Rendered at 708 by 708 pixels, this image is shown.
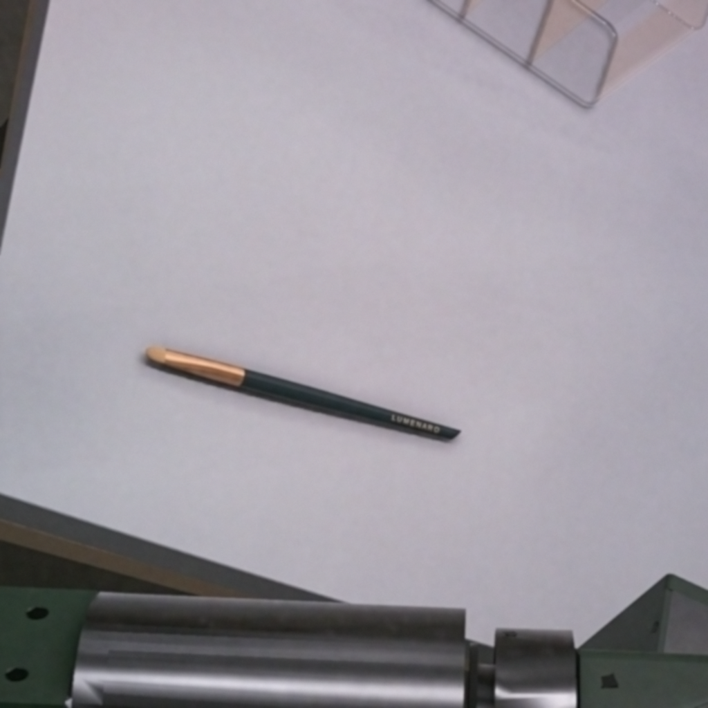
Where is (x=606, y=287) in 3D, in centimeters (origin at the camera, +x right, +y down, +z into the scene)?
(12.1, -3.2, 100.1)

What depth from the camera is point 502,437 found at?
0.94 m

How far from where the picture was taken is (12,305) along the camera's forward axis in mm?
830

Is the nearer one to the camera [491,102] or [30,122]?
[30,122]

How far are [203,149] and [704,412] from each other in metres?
0.28

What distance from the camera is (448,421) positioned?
3.026ft

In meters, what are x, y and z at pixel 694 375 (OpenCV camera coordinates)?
(0.164, 0.010, 1.010)

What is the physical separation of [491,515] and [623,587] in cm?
7.4

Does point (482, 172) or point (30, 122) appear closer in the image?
point (30, 122)

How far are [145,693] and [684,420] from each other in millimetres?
566

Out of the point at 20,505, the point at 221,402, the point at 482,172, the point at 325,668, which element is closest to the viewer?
the point at 325,668

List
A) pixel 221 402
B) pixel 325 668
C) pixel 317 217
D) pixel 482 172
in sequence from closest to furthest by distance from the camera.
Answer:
1. pixel 325 668
2. pixel 221 402
3. pixel 317 217
4. pixel 482 172

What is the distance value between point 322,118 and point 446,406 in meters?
0.14

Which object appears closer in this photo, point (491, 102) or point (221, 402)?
point (221, 402)

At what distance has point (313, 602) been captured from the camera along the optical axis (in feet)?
1.62

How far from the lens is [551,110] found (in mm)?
1026

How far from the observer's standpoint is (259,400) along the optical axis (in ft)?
2.87

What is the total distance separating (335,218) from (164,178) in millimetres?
84

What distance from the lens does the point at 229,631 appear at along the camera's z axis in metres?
0.48

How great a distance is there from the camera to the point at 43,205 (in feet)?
2.81

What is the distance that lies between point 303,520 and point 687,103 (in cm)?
35.0

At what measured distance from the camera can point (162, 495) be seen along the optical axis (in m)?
0.83

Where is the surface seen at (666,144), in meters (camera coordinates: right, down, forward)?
(0.158, -0.106, 1.060)
